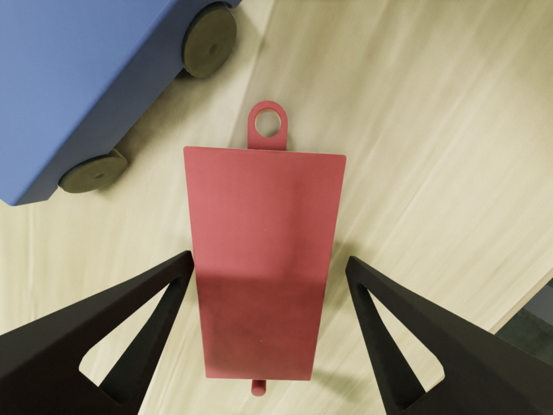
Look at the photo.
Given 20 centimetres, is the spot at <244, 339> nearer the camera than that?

Yep.

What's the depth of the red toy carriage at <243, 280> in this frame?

About 9.1 centimetres.

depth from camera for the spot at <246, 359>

I'd say 10.8 centimetres.

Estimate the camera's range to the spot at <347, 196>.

The camera is 12.5 centimetres from the spot at <347, 196>.

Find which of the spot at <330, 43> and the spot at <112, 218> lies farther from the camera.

It's the spot at <112, 218>.

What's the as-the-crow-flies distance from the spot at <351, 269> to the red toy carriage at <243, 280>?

Straight line: 6.5 centimetres.

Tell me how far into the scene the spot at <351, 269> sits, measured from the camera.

Somewhere near 10.3 centimetres.

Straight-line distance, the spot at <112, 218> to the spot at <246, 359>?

About 14.1 centimetres.

